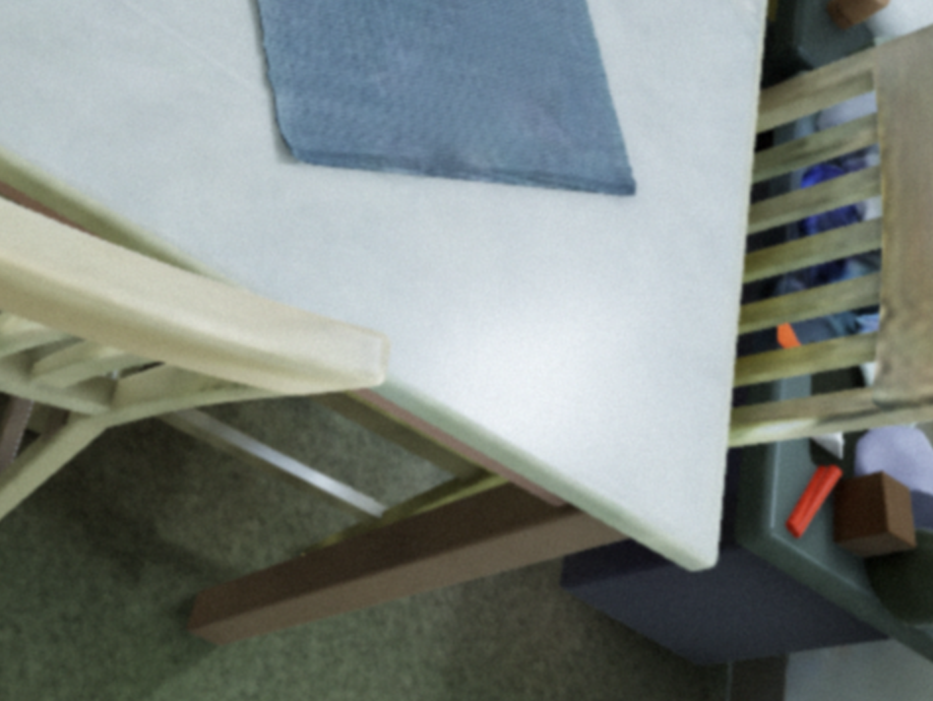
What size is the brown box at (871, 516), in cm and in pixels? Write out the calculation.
Real span ≈ 9.5 cm
Opposite edges: (866, 475), (876, 555)
Span in pixels = √((876 - 866)² + (555 - 475)²) = 81 px
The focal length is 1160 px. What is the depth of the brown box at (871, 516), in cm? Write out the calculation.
Depth = focal length × real span / span in pixels = 1160 × 9.5 / 81 = 136.0 cm
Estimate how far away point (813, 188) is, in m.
1.104
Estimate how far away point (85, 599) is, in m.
1.354
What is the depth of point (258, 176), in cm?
73.1
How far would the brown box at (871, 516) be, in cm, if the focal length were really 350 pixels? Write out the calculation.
Depth = focal length × real span / span in pixels = 350 × 9.5 / 81 = 41.0 cm
